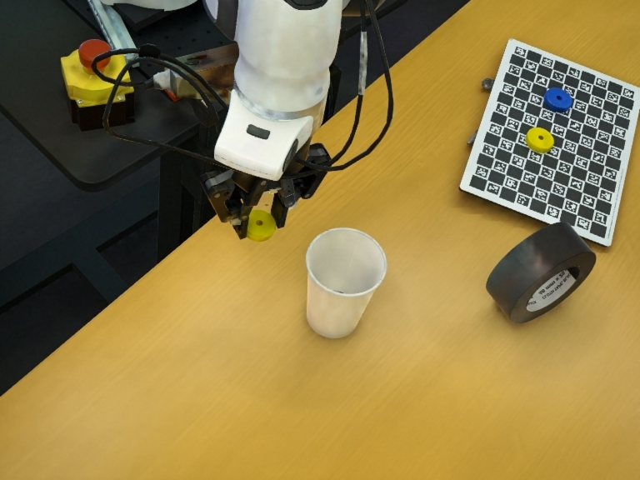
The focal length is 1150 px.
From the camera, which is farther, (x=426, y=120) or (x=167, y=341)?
(x=426, y=120)

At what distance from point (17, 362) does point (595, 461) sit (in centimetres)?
143.7

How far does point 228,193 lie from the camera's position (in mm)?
1140

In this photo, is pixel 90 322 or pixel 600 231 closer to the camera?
pixel 90 322

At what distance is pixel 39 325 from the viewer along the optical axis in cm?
241.1

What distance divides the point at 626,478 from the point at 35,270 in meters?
1.478

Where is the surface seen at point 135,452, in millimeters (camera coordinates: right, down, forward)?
(-191, 220, 1186)

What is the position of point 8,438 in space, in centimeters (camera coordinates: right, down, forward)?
(-32.0, 20.4, 117.6)

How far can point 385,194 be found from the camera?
56.64 inches

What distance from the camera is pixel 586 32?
167.5 cm

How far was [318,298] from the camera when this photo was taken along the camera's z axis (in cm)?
124.0

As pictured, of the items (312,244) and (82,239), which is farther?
(82,239)

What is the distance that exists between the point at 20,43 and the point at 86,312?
104.7cm

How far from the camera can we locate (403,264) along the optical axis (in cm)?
137.7

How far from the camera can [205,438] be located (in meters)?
1.205

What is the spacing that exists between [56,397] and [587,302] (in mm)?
630

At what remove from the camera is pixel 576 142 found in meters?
1.518
